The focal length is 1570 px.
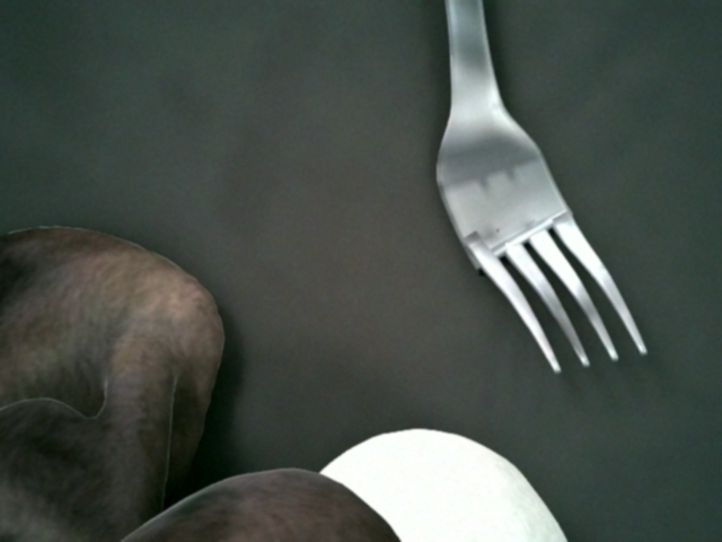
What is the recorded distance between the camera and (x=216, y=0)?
339 millimetres

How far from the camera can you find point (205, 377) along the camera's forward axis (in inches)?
12.48

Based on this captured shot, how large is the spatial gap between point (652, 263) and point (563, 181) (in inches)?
0.99

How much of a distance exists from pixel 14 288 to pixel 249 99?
0.063m

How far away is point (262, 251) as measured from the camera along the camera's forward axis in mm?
331

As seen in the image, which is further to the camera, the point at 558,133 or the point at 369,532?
the point at 558,133

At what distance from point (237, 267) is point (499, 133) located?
61 millimetres

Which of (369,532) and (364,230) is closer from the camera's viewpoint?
(369,532)

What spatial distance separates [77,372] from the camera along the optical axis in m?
0.318

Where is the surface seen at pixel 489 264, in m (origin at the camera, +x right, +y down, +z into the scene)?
(0.026, -0.001, 0.322)

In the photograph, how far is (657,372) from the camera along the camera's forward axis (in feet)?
1.051

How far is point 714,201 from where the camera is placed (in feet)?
1.063

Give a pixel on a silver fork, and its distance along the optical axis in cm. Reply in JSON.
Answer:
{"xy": [510, 173], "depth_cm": 32.5}

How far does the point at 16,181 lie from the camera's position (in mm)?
338

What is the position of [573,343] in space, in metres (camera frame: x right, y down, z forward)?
(0.041, 0.014, 0.307)

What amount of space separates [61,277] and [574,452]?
0.365ft

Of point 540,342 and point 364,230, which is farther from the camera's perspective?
point 364,230

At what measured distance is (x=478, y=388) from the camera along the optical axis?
0.323 metres
